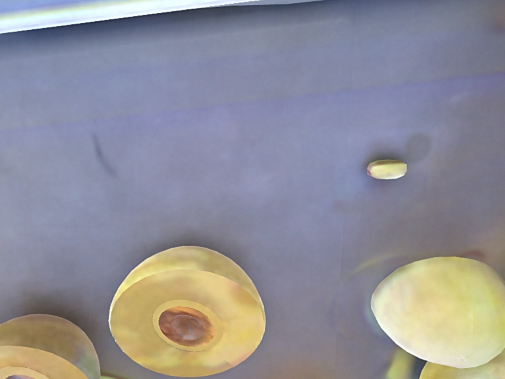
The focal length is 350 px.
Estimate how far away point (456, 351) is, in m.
0.147
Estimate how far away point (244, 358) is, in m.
0.150
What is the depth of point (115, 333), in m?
0.143
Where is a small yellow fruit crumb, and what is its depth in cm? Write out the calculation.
Location: (393, 171)
Edge pixels: (366, 169), (406, 169)
Size in pixels = 406 - 366 = 40 px
Real size ≈ 1.5 cm
Distance from the camera = focal length · real size / size in pixels = 350 · 1.5 / 40 = 13.1 cm
